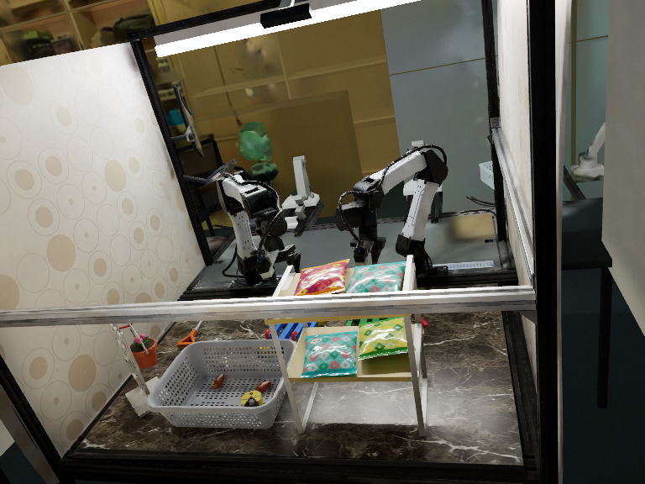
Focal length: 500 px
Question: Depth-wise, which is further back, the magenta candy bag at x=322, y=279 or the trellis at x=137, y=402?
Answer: the trellis

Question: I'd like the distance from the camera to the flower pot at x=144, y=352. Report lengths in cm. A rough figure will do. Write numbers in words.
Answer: one hundred thirty-six centimetres

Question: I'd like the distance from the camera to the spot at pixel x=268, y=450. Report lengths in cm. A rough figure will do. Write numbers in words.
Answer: one hundred eighteen centimetres

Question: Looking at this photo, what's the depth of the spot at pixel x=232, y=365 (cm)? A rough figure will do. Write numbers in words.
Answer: one hundred forty-three centimetres

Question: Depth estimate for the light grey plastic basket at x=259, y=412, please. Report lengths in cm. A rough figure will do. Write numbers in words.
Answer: one hundred fifteen centimetres

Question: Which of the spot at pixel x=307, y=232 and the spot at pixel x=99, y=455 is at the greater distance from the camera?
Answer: the spot at pixel x=307, y=232

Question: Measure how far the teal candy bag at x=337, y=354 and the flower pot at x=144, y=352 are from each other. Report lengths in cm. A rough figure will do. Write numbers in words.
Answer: fifty-six centimetres

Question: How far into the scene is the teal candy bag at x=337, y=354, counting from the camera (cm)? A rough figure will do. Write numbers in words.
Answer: one hundred fourteen centimetres

